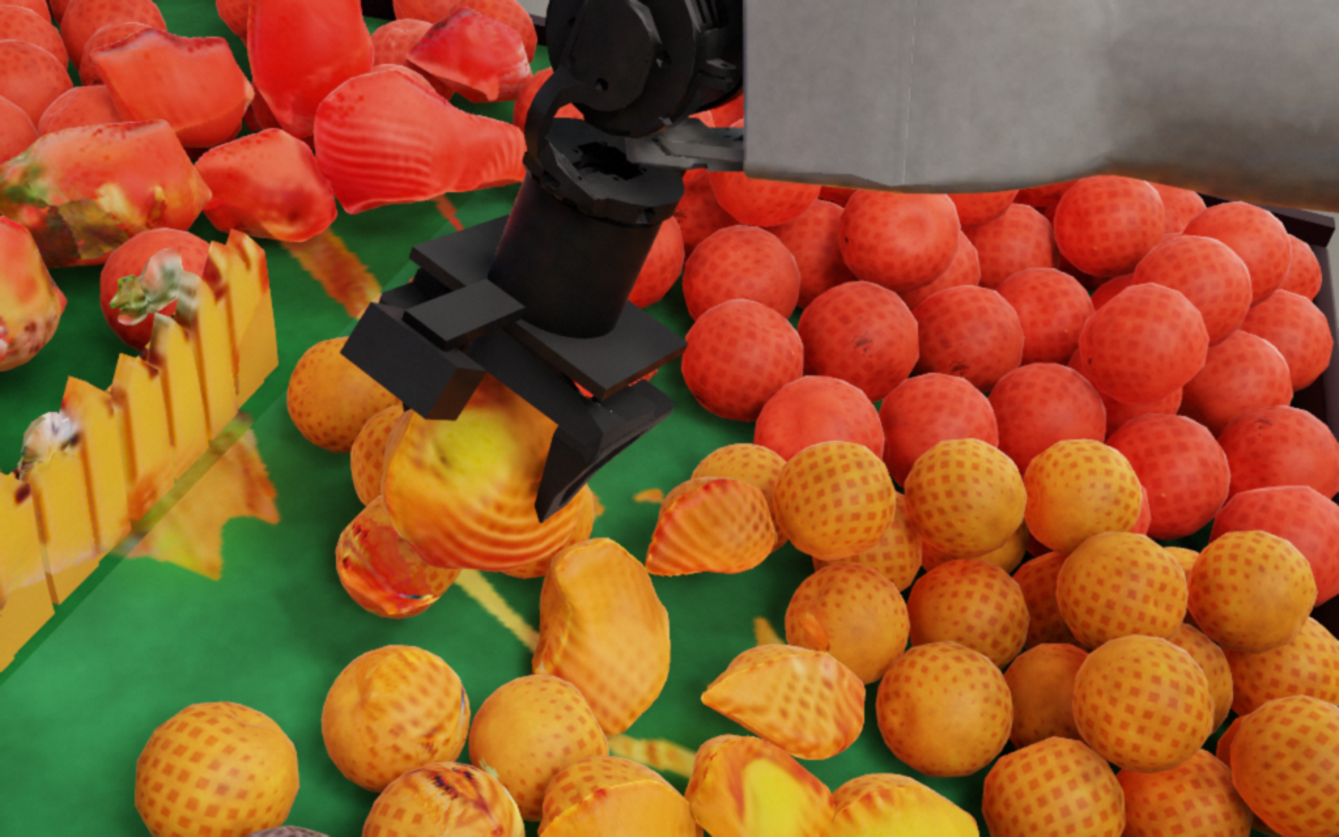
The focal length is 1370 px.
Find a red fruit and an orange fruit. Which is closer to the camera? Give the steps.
Red fruit: pixel (477, 59), depth: about 107.5 cm
Orange fruit: pixel (747, 535), depth: about 72.9 cm
Comparison: 72.9 < 107.5
Closer: orange fruit
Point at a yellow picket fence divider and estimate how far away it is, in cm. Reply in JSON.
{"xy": [192, 379], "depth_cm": 77.2}
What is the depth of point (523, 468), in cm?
58.5
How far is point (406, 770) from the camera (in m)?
0.625
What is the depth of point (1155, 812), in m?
0.684
